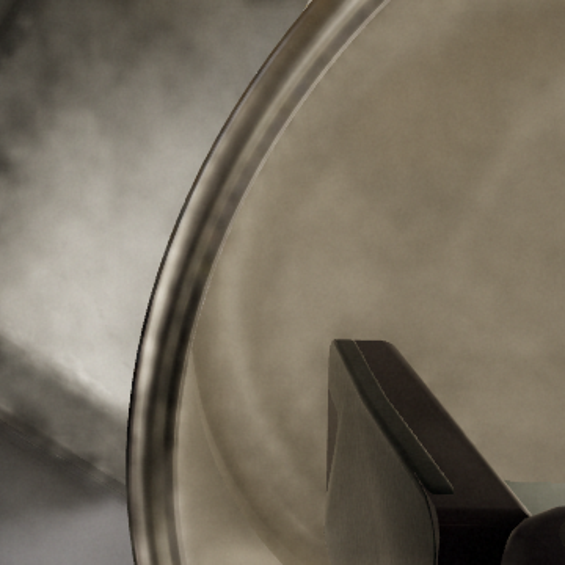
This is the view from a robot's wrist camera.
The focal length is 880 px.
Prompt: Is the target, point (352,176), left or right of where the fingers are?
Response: Right

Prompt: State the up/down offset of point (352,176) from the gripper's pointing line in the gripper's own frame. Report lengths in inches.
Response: Up 0.8 inches

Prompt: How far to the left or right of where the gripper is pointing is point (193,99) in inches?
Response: Right 0.2 inches

